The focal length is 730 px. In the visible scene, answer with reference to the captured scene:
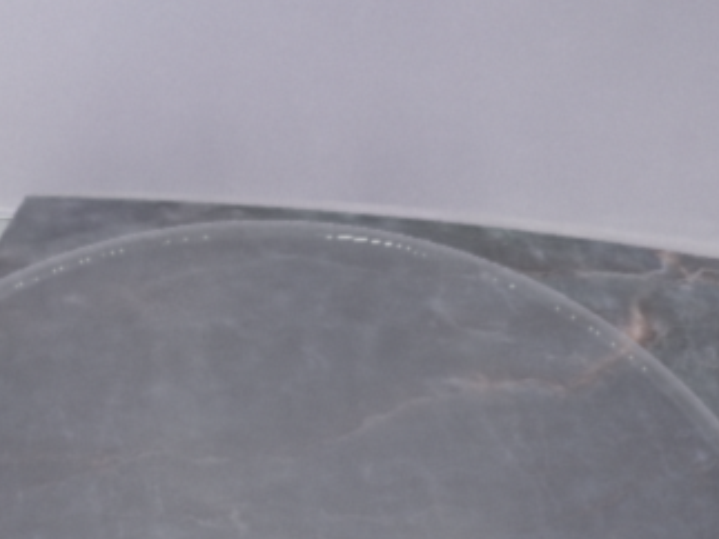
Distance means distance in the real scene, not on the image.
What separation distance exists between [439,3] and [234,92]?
115 mm

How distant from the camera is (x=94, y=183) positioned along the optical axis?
0.411 meters

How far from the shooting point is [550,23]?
34.8cm

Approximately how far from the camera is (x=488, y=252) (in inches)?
15.13

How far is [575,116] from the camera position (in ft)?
1.252

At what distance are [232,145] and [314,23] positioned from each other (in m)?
0.086

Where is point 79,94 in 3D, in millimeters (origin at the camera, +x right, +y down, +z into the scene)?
(-150, -99, 373)

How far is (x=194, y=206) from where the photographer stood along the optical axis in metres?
0.397

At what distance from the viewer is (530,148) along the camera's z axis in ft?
1.296

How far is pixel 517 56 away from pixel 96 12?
8.41 inches

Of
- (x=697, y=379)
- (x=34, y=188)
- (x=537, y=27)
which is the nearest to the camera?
(x=697, y=379)

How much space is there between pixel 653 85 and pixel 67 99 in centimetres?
31.5

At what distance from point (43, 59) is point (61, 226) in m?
0.093

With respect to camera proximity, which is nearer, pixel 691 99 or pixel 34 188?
pixel 691 99

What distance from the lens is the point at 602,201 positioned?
0.416m

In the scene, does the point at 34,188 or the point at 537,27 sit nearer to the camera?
the point at 537,27

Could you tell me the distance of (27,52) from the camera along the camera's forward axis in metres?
0.355

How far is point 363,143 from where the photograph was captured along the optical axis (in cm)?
39.6

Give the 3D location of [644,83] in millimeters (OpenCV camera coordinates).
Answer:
(153, -102, 366)

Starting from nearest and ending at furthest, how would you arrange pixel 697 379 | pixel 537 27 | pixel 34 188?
pixel 697 379 < pixel 537 27 < pixel 34 188

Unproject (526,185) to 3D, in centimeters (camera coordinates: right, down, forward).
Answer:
(9.5, -4.9, 41.1)

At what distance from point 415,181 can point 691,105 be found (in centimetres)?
16.3
